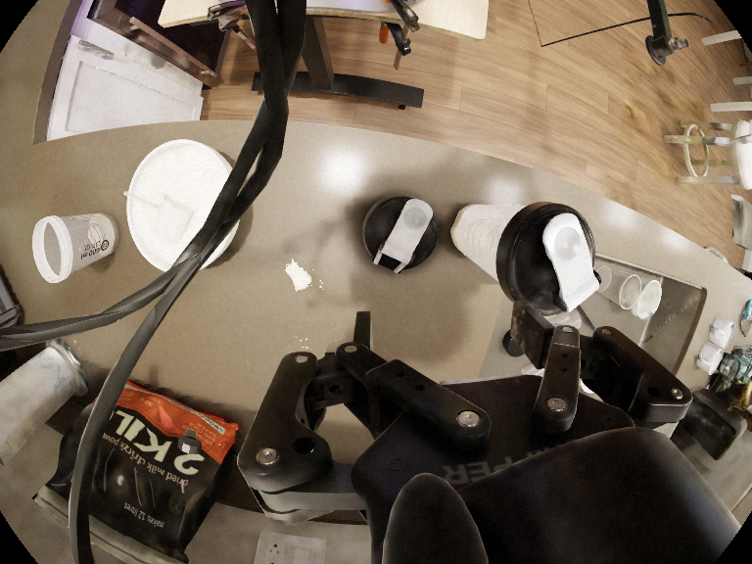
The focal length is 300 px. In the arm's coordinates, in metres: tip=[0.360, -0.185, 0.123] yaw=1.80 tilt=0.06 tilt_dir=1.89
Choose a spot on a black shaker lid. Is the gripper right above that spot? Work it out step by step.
Black shaker lid: pixel (400, 233)
Spot straight below the gripper: (398, 249)
Offset right in the picture: about 0.003 m
Offset up in the picture: about 0.019 m
Picture right, in the arm's axes = (cos(yaw), sin(yaw)) = (cos(1.80), sin(1.80)) = (-0.227, 0.974)
Picture up, in the arm's axes = (-sin(yaw), cos(yaw)) = (-0.974, -0.227)
Move = offset right * picture right + offset up * picture up = 0.003 * (-0.227, 0.974) + 0.019 * (-0.974, -0.227) = (-0.019, -0.001) m
New position = tip + move = (0.360, -0.185) + (-0.019, -0.001) = (0.341, -0.186) m
Distance to move = sqrt((-0.019)^2 + (-0.001)^2) = 0.019 m
Lined up (within 0.02 m)? 0.019 < 0.02, so yes
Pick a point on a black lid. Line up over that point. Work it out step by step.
Black lid: pixel (552, 273)
Spot straight below the gripper: (398, 249)
Offset right in the picture: about 0.096 m
Offset up in the picture: about 0.008 m (measured in the arm's xy plane; from this camera angle, the point appears below the landing spot)
Picture right, in the arm's axes = (cos(yaw), sin(yaw)) = (cos(1.80), sin(1.80)) = (-0.227, 0.974)
Picture up, in the arm's axes = (-sin(yaw), cos(yaw)) = (-0.974, -0.227)
Move = offset right * picture right + offset up * picture up = 0.096 * (-0.227, 0.974) + 0.008 * (-0.974, -0.227) = (-0.030, 0.092) m
New position = tip + move = (0.360, -0.185) + (-0.030, 0.092) = (0.330, -0.093) m
Distance to move = sqrt((-0.030)^2 + 0.092^2) = 0.097 m
Lined up before the move (within 0.02 m)? 0.097 >= 0.02, so no
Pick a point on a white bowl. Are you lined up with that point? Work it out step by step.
White bowl: pixel (185, 142)
Spot straight below the gripper: (398, 249)
Offset right in the picture: about -0.237 m
Offset up in the picture: about 0.154 m
Picture right, in the arm's axes = (cos(yaw), sin(yaw)) = (cos(1.80), sin(1.80)) = (-0.227, 0.974)
Picture up, in the arm's axes = (-sin(yaw), cos(yaw)) = (-0.974, -0.227)
Move = offset right * picture right + offset up * picture up = -0.237 * (-0.227, 0.974) + 0.154 * (-0.974, -0.227) = (-0.096, -0.266) m
New position = tip + move = (0.360, -0.185) + (-0.096, -0.266) = (0.264, -0.451) m
Distance to move = sqrt((-0.096)^2 + (-0.266)^2) = 0.283 m
Lined up (within 0.02 m)? 0.283 >= 0.02, so no
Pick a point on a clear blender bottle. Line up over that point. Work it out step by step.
Clear blender bottle: pixel (473, 227)
Spot straight below the gripper: (398, 249)
Offset right in the picture: about 0.079 m
Offset up in the picture: about 0.027 m
Picture right, in the arm's axes = (cos(yaw), sin(yaw)) = (cos(1.80), sin(1.80)) = (-0.227, 0.974)
Picture up, in the arm's axes = (-sin(yaw), cos(yaw)) = (-0.974, -0.227)
Move = offset right * picture right + offset up * picture up = 0.079 * (-0.227, 0.974) + 0.027 * (-0.974, -0.227) = (-0.044, 0.071) m
New position = tip + move = (0.360, -0.185) + (-0.044, 0.071) = (0.316, -0.114) m
Distance to move = sqrt((-0.044)^2 + 0.071^2) = 0.084 m
Lined up before the move (within 0.02 m)? 0.084 >= 0.02, so no
